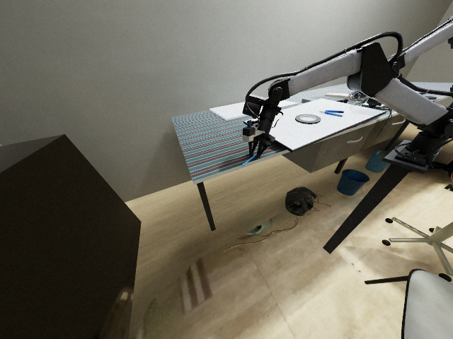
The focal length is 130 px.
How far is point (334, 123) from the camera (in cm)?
64.8
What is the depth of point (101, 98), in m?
1.000
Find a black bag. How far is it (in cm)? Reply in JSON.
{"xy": [299, 205], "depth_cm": 116.5}
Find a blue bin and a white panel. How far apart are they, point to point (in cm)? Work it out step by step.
Blue bin: pixel (346, 186), depth ≈ 127.8 cm
White panel: pixel (227, 111), depth ≈ 115.3 cm
Offset across the image ≈ 133.7 cm
Depth offset = 127.8 - 115.3 = 12.5 cm
Straight-line distance = √(offset across the image² + depth offset²) = √(133.7² + 12.5²) = 134.3 cm
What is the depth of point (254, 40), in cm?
119.1
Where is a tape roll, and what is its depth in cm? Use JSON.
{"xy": [298, 120], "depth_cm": 69.7}
